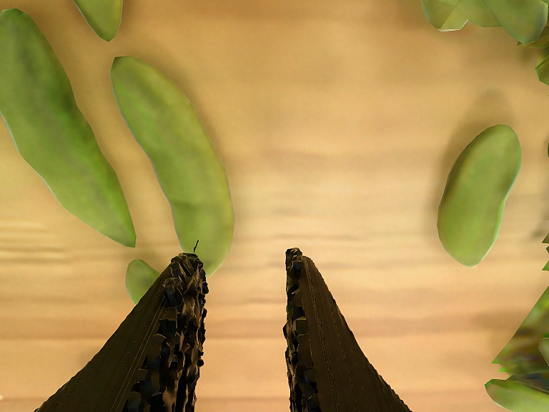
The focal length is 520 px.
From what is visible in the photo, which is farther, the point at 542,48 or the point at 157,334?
the point at 542,48

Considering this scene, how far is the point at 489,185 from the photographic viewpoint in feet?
0.35

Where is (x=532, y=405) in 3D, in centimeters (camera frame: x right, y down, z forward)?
(7.3, 5.6, 14.7)

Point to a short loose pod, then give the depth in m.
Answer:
[461,205], 0.114 m

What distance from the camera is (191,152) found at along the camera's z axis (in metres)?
0.10

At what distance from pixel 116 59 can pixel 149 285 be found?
0.06 meters

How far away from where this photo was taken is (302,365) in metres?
0.07

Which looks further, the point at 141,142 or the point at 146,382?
the point at 141,142

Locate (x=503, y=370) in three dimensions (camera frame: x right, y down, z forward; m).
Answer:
(0.076, 0.054, 0.173)

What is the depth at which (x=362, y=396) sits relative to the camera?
6.1 centimetres

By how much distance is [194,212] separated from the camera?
0.358ft

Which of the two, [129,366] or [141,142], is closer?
[129,366]

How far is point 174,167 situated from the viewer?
10.1 cm

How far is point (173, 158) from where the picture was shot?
99mm

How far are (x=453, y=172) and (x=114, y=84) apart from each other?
2.77 inches

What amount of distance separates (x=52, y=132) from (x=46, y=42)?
16 mm

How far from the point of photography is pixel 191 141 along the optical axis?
0.10 m
